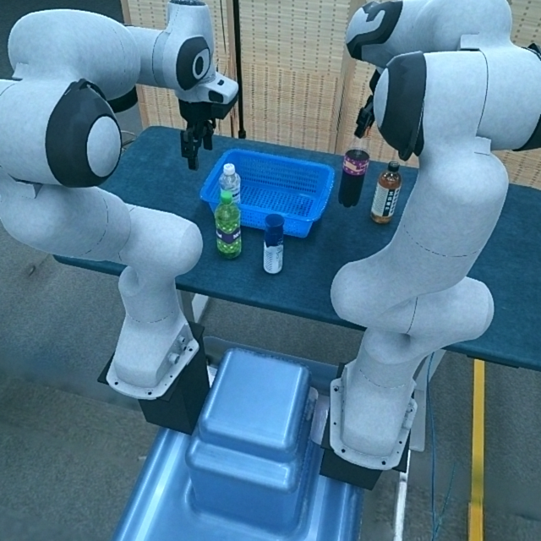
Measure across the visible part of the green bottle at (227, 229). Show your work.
True span ≈ 6.1 cm
Opposite edges: (216, 230), (239, 229)
Span in pixels = √((239 - 216)² + (230 - 229)²) = 23 px
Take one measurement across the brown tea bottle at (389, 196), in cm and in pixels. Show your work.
True span ≈ 6.2 cm
Opposite edges: (375, 193), (397, 198)
Span in pixels = √((397 - 375)² + (198 - 193)²) = 23 px
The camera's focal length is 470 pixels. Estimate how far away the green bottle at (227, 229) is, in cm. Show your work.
Distance from the camera = focal length × true span / span in pixels = 470 × 6.1 / 23 = 124.7 cm
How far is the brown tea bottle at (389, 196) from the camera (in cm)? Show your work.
Distance from the camera = focal length × true span / span in pixels = 470 × 6.2 / 23 = 126.7 cm
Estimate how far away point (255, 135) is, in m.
2.33
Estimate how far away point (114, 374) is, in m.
1.02
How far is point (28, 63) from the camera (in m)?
0.53
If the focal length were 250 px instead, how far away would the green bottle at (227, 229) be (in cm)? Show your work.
Distance from the camera = focal length × true span / span in pixels = 250 × 6.1 / 23 = 66.3 cm
